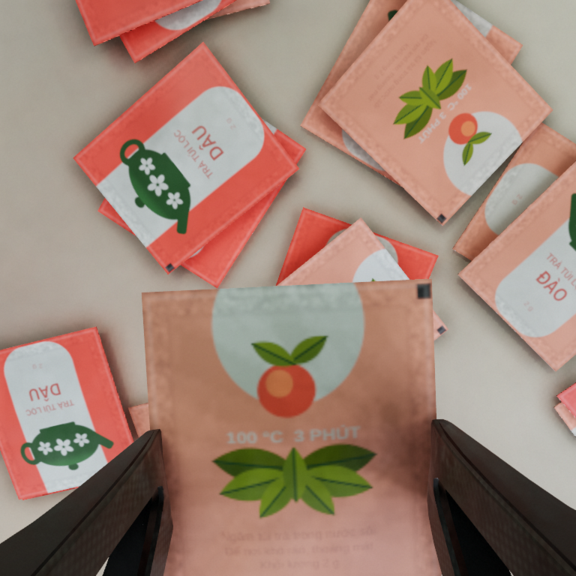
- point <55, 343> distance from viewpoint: 19.8 cm
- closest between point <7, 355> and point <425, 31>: point <425, 31>
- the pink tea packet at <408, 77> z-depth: 17.4 cm
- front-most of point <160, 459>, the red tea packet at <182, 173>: point <160, 459>
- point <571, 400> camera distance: 19.8 cm
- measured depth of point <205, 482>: 9.6 cm
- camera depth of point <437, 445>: 8.9 cm
